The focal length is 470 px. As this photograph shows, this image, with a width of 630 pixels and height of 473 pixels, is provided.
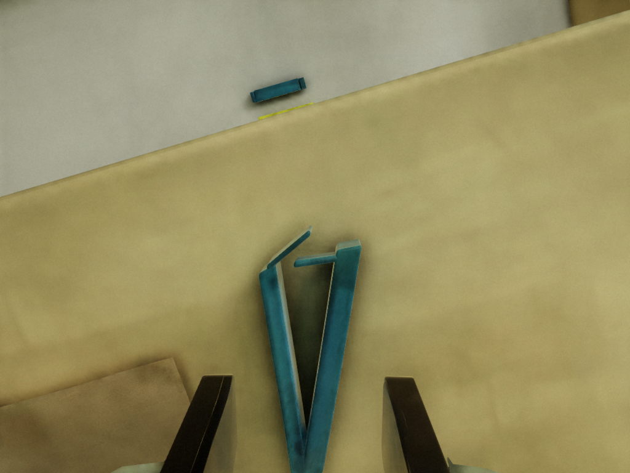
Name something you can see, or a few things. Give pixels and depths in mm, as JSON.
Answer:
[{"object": "teal clip", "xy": [267, 93], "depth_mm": 520}, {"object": "blue clip", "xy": [303, 448], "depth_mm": 134}]

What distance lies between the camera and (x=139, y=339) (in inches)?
5.50

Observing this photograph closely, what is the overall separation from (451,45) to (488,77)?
0.443 metres

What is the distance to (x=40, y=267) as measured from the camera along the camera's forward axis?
135 millimetres

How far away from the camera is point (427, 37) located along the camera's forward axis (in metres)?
0.518

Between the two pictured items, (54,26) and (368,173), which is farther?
(54,26)

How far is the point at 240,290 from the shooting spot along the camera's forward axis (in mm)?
137

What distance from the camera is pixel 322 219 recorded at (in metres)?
0.132

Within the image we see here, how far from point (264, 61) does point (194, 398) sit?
48.5 centimetres

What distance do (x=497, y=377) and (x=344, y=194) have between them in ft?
0.241

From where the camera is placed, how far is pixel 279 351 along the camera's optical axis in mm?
128

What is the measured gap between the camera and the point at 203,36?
51.6 centimetres

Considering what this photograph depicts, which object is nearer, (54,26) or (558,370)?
(558,370)

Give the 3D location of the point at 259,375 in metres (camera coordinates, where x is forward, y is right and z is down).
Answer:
(0.142, -0.017, 0.042)

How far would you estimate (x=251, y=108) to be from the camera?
1.748ft

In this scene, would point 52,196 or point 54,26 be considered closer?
point 52,196

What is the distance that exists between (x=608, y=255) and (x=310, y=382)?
0.311 ft

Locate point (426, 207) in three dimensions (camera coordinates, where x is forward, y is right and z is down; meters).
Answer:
(0.132, 0.031, -0.008)
